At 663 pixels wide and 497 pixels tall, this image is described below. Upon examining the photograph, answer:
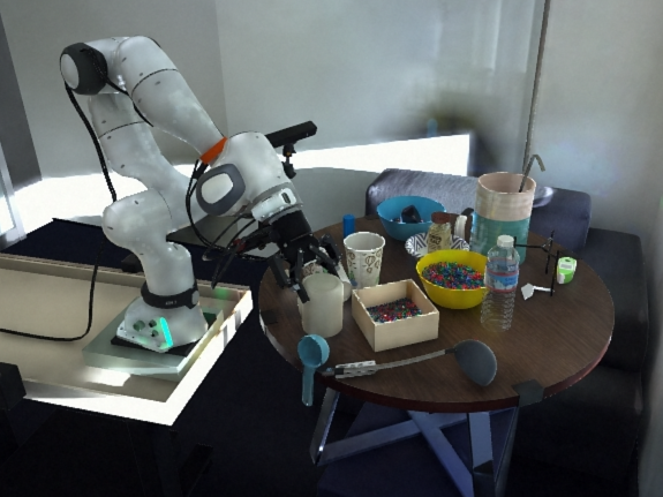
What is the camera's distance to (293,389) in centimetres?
264.3

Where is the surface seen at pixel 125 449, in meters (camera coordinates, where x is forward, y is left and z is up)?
(2.091, 0.681, -0.664)

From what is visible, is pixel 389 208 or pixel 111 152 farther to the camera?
pixel 389 208

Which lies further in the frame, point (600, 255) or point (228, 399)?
point (228, 399)

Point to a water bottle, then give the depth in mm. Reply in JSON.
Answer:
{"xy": [502, 283], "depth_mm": 1154}

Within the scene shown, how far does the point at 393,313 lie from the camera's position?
1.26 m

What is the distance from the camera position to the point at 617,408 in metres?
1.97

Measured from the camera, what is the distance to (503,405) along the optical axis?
1056mm

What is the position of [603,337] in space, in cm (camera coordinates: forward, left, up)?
(119.0, -53.2, -17.4)

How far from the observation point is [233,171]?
1.19 m

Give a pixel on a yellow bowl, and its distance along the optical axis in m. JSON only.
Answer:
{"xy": [446, 284], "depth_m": 1.335}

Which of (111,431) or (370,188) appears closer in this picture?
(111,431)

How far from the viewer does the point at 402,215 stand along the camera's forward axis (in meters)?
1.58

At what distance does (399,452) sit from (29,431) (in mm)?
1653

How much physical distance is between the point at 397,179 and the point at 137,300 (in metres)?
1.49

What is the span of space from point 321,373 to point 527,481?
140.9 cm

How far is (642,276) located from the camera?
7.486 ft

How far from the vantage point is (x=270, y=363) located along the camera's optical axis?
280.0 cm

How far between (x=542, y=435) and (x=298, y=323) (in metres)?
1.26

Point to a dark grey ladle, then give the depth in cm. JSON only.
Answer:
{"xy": [476, 356], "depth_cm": 104.5}

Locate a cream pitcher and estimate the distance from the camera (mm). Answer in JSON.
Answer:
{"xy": [326, 293], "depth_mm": 1156}

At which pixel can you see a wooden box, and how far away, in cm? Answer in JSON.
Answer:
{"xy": [390, 293], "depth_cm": 128.2}

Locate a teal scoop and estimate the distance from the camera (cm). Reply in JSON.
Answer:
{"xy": [308, 349], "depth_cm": 115.9}
